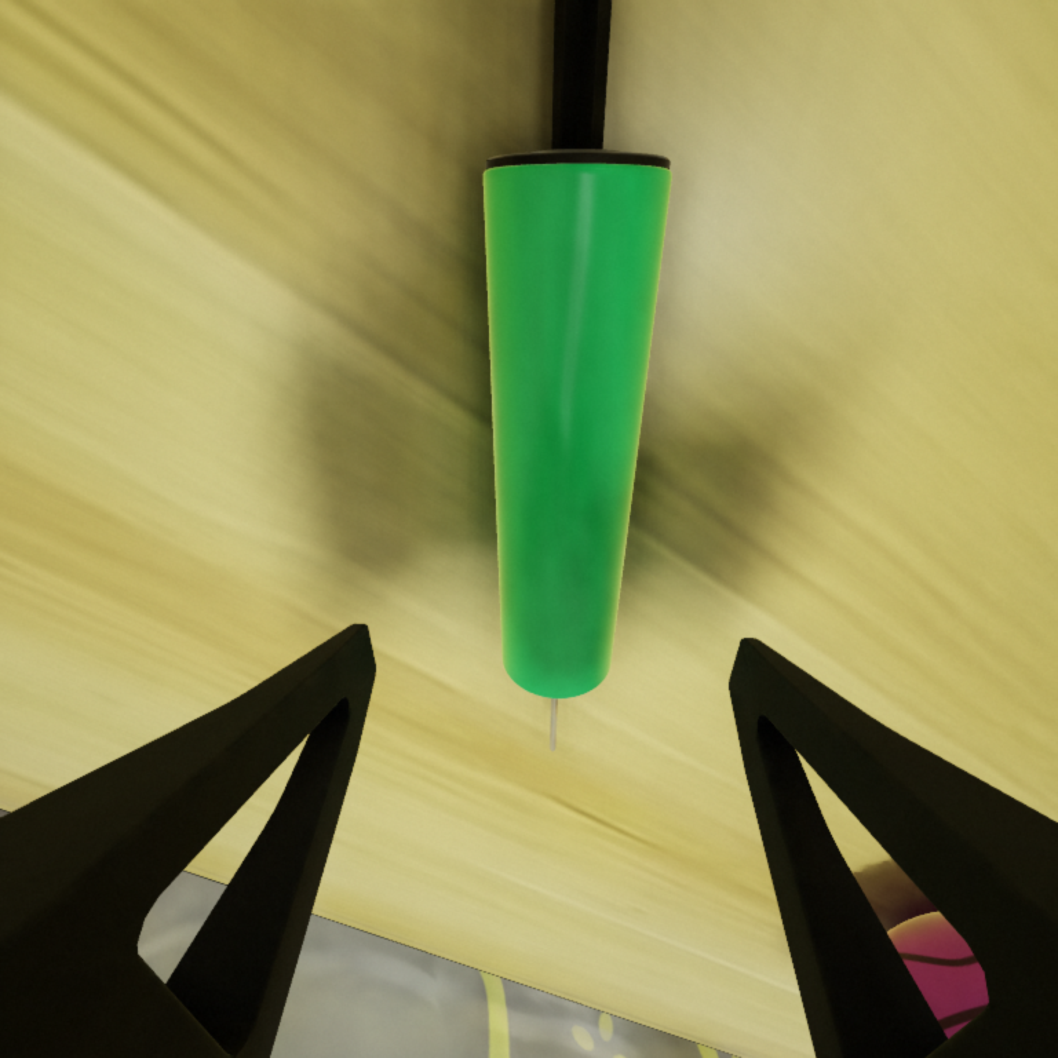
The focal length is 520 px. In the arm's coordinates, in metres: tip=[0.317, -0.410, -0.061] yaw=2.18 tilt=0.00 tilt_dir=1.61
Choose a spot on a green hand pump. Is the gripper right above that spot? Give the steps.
Green hand pump: at (543, 292)
Spot straight below the gripper: (551, 630)
Gap right in the picture: about -0.004 m
Gap up in the picture: about 0.068 m
Picture right, in the arm's axes = (cos(yaw), sin(yaw)) = (cos(2.18), sin(2.18)) = (-0.572, 0.820)
Picture up, in the arm's axes = (-sin(yaw), cos(yaw)) = (-0.820, -0.572)
Move = gap right * picture right + gap up * picture up = -0.004 * (-0.572, 0.820) + 0.068 * (-0.820, -0.572) = (-0.053, -0.042) m
New position = tip + move = (0.317, -0.410) + (-0.053, -0.042) = (0.264, -0.452) m
Length of the move = sqrt((-0.053)^2 + (-0.042)^2) = 0.068 m
Lined up (within 0.02 m)? 0.068 >= 0.02, so no
